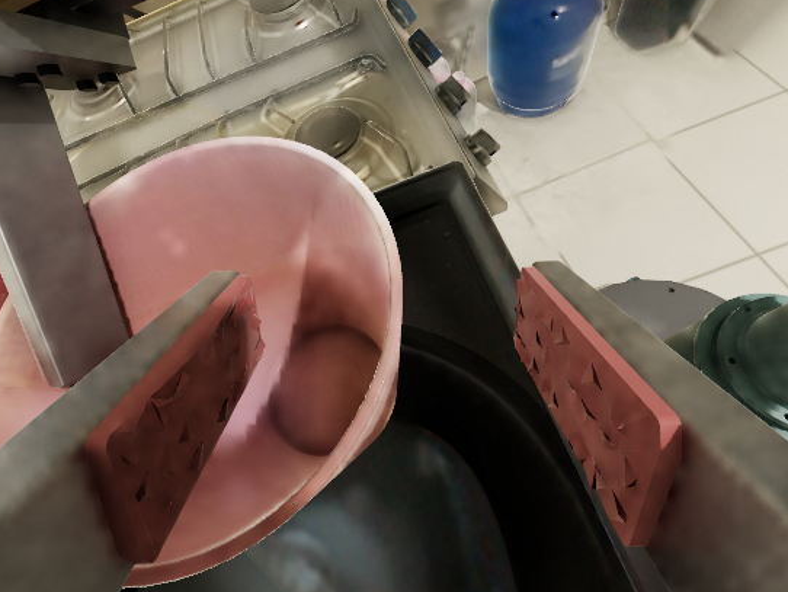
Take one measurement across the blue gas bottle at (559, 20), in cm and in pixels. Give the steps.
Physical size ≈ 32.9 cm
Edge pixels: (491, 2), (598, 31)
Apparent size = √((598 − 491)² + (31 − 2)²) = 111 px
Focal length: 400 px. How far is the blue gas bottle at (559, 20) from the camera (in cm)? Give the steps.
Depth = focal length × physical size ÷ apparent size = 400 × 32.9 ÷ 111 = 118.6 cm
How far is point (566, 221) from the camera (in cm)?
125.1
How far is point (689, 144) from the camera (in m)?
1.279
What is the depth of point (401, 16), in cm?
52.7
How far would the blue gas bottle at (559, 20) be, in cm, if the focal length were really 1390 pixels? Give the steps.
Depth = focal length × physical size ÷ apparent size = 1390 × 32.9 ÷ 111 = 412.0 cm
